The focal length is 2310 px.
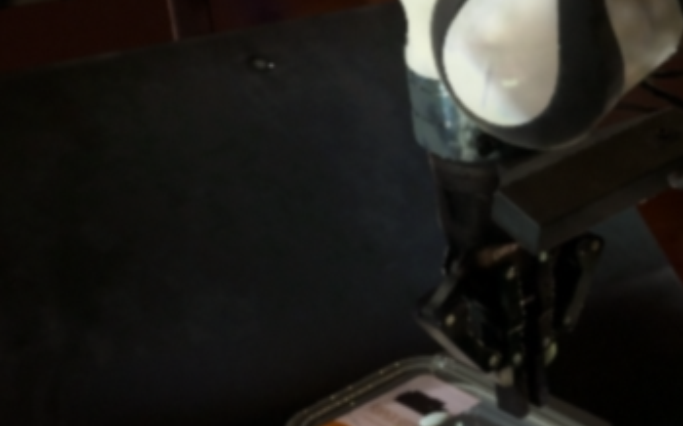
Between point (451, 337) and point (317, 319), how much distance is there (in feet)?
1.268

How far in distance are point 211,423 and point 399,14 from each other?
27.69 inches

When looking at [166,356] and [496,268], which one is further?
[166,356]

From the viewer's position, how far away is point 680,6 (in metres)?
1.100

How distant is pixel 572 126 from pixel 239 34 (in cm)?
109.6

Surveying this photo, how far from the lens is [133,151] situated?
1.971m

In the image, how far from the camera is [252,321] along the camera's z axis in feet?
5.508

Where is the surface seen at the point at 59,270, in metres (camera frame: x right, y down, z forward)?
(-0.217, 0.044, 1.792)

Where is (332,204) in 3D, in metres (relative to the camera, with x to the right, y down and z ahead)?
(-0.007, -0.007, 1.831)

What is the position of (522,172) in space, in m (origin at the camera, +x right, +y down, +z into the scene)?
(0.095, -0.021, 1.218)

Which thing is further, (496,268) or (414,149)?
(414,149)

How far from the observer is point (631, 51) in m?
1.114

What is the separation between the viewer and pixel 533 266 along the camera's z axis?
4.309 feet

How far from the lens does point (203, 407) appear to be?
1.581 m

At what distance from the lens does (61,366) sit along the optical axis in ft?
5.440

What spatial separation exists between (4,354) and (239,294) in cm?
17.6

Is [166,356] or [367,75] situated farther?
[367,75]

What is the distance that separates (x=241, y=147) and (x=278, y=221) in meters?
0.151

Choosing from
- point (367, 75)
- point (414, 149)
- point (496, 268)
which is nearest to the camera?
point (496, 268)

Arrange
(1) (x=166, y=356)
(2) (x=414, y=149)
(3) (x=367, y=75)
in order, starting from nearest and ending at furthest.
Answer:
(1) (x=166, y=356) < (2) (x=414, y=149) < (3) (x=367, y=75)

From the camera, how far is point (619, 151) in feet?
4.045

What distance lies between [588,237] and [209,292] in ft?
1.508

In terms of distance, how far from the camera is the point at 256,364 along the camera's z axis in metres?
1.623
